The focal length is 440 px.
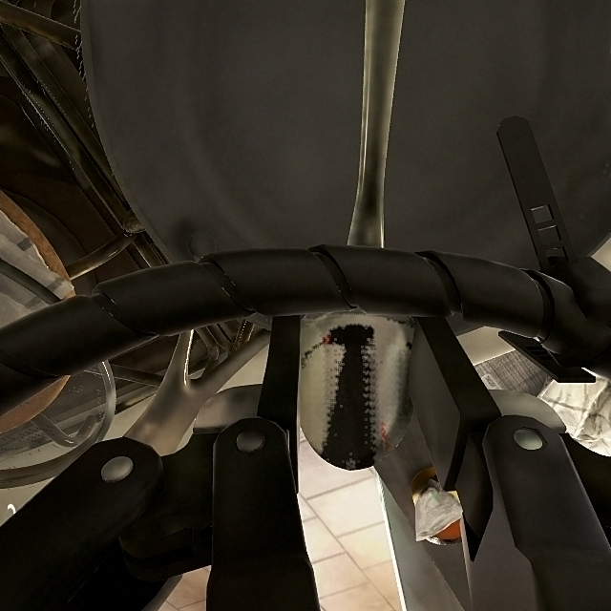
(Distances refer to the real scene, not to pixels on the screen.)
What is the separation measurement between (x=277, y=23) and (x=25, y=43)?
11.8 cm

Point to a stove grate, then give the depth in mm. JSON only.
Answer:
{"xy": [13, 60], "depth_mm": 199}

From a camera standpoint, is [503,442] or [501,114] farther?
[501,114]

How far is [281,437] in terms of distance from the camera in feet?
0.228

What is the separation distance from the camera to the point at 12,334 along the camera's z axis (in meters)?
0.067

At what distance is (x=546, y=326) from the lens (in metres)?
0.079

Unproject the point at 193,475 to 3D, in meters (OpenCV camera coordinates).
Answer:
(-0.017, 0.027, 0.069)

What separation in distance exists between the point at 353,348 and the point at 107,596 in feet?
0.241

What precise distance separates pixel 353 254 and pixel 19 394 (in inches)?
2.24

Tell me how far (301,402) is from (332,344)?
18mm

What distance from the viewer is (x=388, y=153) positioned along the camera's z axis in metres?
0.195

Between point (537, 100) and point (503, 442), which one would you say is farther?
point (537, 100)

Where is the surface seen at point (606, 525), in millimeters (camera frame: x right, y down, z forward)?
(45, 33, 66)

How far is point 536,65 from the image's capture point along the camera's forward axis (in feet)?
0.591

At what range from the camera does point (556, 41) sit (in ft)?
0.575

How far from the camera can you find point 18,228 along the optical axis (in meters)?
0.189

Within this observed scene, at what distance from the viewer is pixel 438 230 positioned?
21.4 centimetres

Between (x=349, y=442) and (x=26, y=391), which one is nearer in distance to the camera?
(x=26, y=391)
